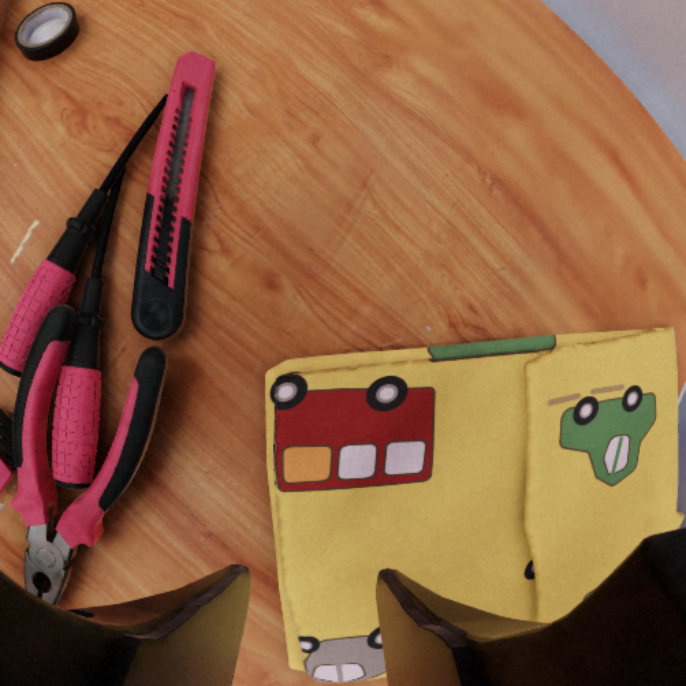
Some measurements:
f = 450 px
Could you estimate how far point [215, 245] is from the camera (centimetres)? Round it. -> 21 centimetres.
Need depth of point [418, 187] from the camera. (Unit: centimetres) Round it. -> 24 centimetres.
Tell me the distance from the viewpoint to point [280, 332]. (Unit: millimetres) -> 215 millimetres.
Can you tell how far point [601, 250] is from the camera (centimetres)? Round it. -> 26 centimetres.
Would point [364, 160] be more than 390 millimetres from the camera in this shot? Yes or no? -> No.
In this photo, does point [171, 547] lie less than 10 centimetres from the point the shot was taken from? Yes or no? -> No.
